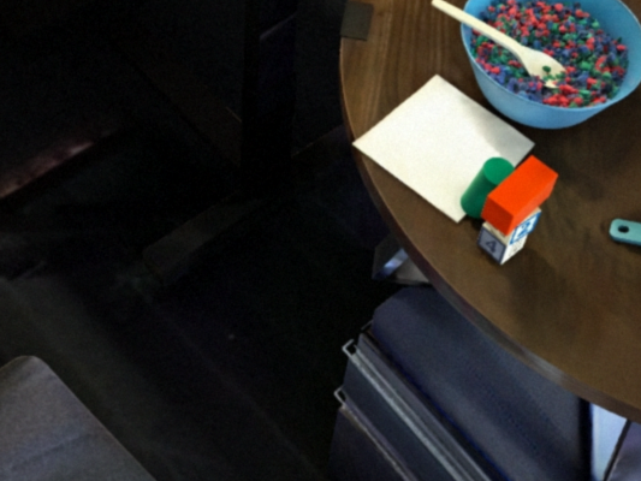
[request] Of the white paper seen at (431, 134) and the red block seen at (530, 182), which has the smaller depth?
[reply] the red block
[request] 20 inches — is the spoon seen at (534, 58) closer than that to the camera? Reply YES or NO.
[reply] NO
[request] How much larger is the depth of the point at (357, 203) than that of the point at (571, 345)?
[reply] ~53.0 inches
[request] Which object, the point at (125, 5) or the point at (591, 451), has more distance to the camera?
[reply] the point at (125, 5)
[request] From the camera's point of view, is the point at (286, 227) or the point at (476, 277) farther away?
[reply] the point at (286, 227)
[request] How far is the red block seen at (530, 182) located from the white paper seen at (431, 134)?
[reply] ~6.1 inches
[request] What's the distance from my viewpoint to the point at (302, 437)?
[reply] ~75.1 inches
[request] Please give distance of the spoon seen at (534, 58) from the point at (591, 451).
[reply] ~20.7 inches
